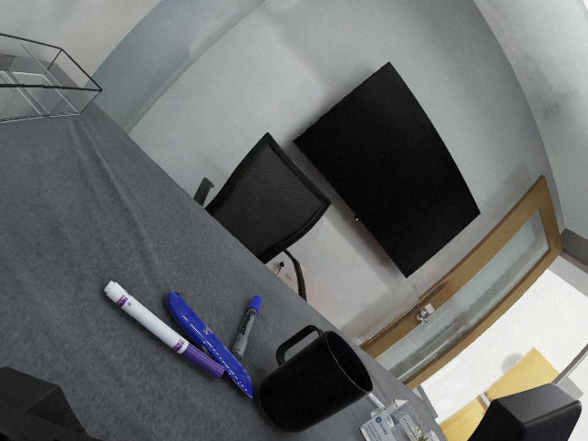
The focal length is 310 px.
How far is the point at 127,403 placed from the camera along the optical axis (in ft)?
0.560

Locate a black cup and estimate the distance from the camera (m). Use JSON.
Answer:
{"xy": [329, 390], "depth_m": 0.259}

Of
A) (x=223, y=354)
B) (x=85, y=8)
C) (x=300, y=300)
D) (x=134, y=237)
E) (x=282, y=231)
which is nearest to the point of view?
(x=223, y=354)

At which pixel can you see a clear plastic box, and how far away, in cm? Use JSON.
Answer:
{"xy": [399, 417], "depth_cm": 38.2}

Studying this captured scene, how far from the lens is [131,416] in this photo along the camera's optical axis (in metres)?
0.162

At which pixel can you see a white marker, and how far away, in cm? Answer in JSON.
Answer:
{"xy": [173, 338], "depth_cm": 24.9}

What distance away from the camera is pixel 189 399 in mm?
218

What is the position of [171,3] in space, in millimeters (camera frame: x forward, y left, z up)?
(1373, 682, 1259)

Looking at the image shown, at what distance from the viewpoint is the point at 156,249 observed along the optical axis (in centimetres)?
35.8

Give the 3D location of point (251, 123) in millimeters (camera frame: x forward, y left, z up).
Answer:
(1690, 240, 554)

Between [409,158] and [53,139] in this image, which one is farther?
[409,158]

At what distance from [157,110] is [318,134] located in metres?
0.930

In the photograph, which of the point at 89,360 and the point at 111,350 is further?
the point at 111,350

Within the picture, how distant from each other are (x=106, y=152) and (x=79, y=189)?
0.141 m

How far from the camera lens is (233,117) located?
166.5 centimetres

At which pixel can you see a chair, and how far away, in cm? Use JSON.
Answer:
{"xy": [273, 208], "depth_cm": 134.2}

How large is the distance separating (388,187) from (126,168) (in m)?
1.602

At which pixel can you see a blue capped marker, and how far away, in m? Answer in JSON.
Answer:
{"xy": [242, 341], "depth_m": 0.340}

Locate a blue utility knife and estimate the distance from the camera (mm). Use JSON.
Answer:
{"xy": [228, 362], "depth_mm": 288}

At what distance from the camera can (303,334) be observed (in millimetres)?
351

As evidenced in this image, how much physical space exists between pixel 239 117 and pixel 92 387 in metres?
1.677

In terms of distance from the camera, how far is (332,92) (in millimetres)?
1692

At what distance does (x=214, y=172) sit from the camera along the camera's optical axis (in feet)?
5.752
